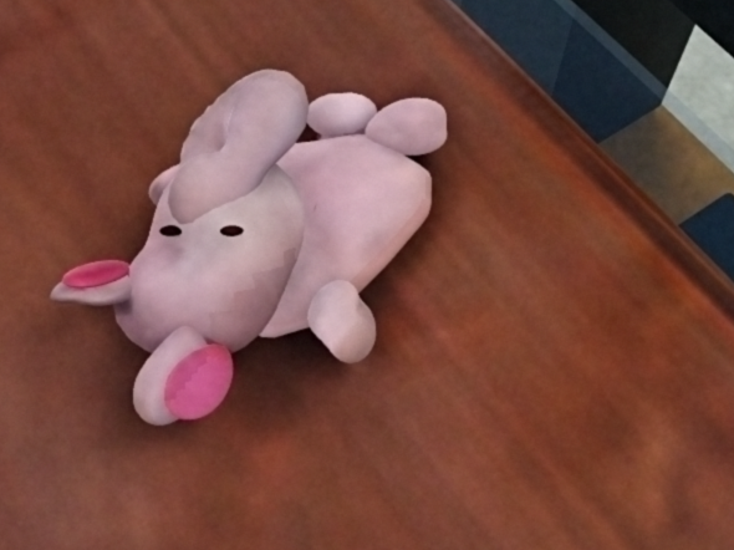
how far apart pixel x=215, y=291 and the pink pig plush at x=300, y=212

approx. 2.1 centimeters

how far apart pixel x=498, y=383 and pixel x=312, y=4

approx. 10.1 centimeters

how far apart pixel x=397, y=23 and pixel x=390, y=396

approx. 9.2 centimeters

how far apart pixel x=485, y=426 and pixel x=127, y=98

approx. 10.5 centimeters

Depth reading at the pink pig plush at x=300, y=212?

approx. 17.8 centimeters

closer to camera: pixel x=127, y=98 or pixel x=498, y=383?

pixel x=498, y=383

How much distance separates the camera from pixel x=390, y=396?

approx. 18.8 centimeters

